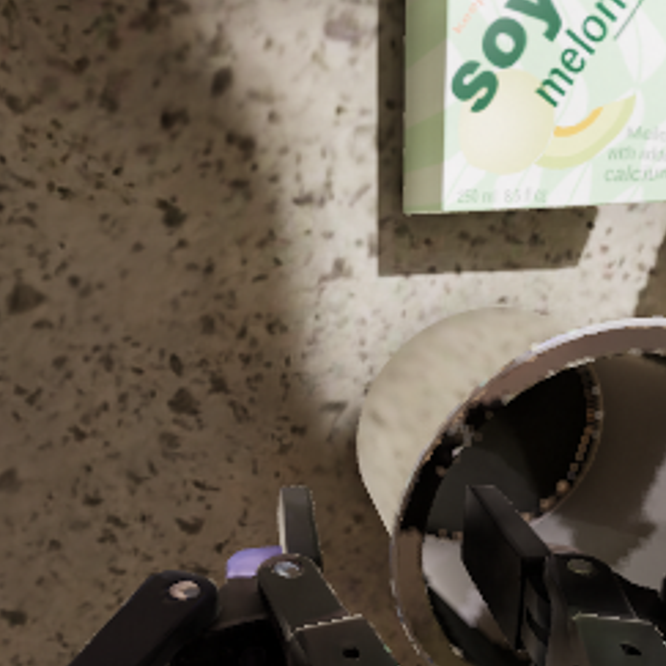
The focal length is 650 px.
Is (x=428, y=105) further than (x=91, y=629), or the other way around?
(x=91, y=629)

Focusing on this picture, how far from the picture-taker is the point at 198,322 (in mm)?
209

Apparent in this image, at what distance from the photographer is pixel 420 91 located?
0.637 feet

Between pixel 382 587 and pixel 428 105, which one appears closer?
pixel 428 105

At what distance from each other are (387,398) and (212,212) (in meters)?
0.08

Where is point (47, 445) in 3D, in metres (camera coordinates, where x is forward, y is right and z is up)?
(0.206, -0.096, -0.038)

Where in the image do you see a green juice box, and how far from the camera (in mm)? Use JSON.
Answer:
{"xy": [601, 37], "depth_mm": 180}

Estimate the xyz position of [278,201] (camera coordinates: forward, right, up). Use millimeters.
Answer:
(208, -19, 40)

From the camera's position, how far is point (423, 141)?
0.19 meters

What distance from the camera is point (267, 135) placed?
0.671 feet

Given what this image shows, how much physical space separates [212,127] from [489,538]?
0.14m

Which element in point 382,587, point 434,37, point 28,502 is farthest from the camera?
point 382,587

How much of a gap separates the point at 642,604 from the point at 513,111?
0.12 m

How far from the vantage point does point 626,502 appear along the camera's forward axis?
214 mm

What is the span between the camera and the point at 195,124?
0.20 m

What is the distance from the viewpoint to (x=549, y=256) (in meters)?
0.23

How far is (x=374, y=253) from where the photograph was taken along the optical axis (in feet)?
0.71

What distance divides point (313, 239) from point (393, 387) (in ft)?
0.18
